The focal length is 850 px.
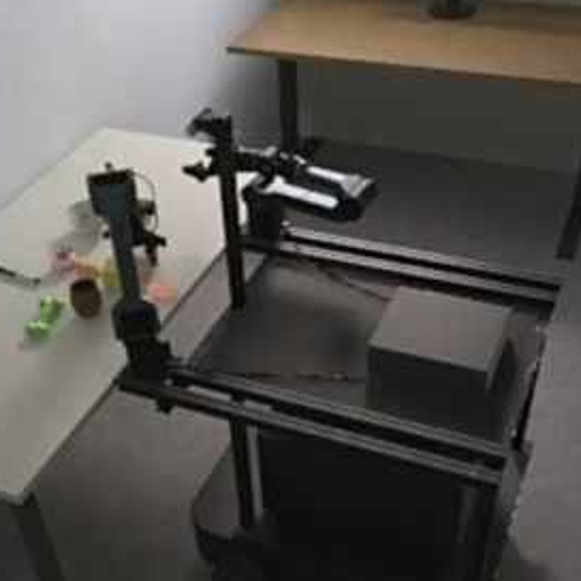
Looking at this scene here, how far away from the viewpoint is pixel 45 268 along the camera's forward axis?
2.215m

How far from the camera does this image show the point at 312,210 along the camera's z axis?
2.157 meters

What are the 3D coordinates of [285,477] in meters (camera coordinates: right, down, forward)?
(-0.015, 0.460, 2.054)

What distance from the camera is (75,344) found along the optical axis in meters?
1.951

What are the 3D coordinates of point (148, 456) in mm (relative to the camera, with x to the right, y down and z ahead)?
(-458, 532, 2674)

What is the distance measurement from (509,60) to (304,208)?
1.430 meters

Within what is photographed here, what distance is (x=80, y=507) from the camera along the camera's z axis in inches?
98.68

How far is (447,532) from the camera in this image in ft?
6.363

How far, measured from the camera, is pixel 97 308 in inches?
79.09

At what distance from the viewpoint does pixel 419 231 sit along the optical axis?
12.114 ft

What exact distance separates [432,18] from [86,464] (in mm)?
2249

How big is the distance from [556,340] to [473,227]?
784 mm

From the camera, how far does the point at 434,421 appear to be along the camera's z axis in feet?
5.717

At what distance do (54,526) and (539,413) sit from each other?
5.157 feet

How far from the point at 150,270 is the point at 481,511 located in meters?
0.994

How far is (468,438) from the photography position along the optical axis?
166.8cm

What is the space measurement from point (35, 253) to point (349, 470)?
1.022m

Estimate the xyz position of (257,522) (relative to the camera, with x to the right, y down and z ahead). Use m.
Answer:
(-0.086, 0.595, 2.134)
